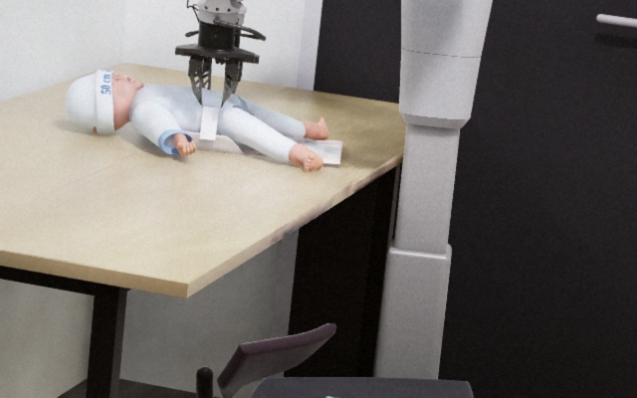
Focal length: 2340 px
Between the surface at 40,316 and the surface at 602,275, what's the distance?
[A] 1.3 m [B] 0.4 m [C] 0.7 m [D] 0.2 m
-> [A] 1.3 m
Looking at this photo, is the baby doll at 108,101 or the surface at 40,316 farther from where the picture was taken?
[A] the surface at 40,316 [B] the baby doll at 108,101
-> [A] the surface at 40,316
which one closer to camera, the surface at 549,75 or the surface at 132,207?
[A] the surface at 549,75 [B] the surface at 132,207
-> [B] the surface at 132,207
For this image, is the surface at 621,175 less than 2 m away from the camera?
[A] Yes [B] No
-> [B] No
